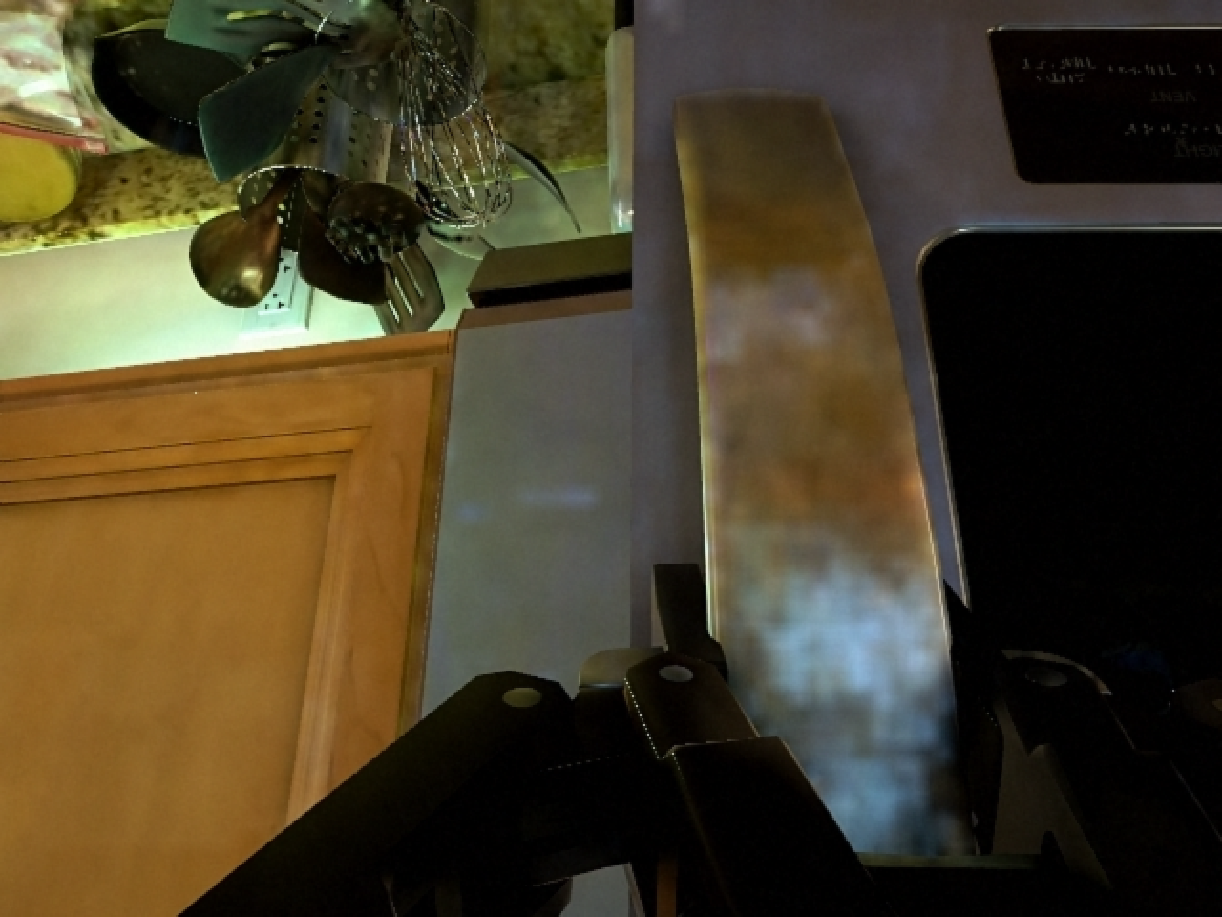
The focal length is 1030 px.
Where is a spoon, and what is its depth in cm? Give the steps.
Location: (237, 270)
Edge pixels: (206, 221), (280, 240)
Size in pixels = sqrt((280 - 206)^2 + (240 - 221)^2) = 76 px
Real size: about 6.3 cm
Depth = focal length * real size / size in pixels = 1030 * 6.3 / 76 = 85.4 cm
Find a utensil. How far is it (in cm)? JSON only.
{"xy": [195, 21], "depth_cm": 65.5}
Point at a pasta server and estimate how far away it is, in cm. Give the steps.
Location: (377, 234)
Edge pixels: (328, 217), (423, 224)
Size in pixels = sqrt((423 - 328)^2 + (224 - 217)^2) = 95 px
Real size: about 7.8 cm
Depth = focal length * real size / size in pixels = 1030 * 7.8 / 95 = 84.6 cm
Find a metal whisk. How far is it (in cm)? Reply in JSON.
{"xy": [405, 4], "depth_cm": 77.9}
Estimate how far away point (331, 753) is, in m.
0.403
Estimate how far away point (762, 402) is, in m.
0.157
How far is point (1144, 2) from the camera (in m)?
0.250
